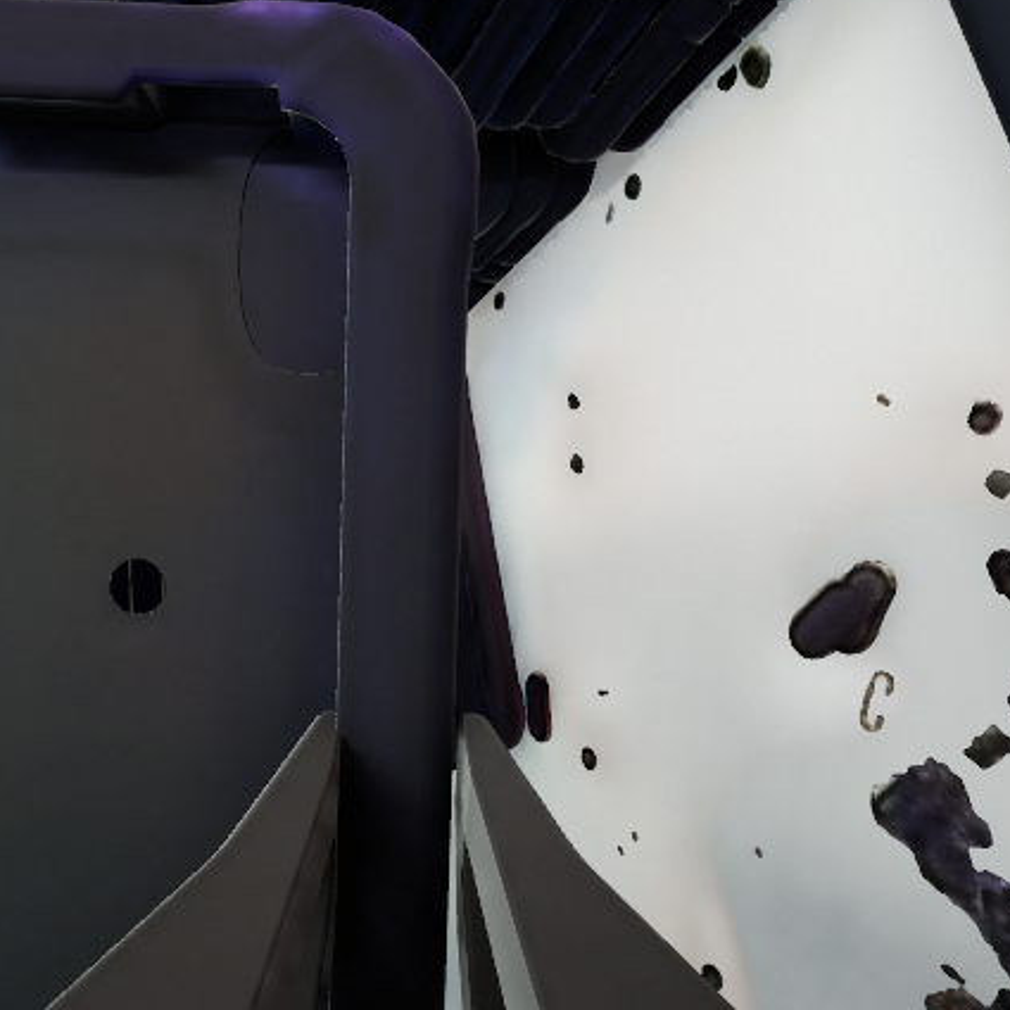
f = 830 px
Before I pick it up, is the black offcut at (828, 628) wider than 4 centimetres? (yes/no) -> no
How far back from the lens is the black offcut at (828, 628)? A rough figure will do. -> around 24 centimetres
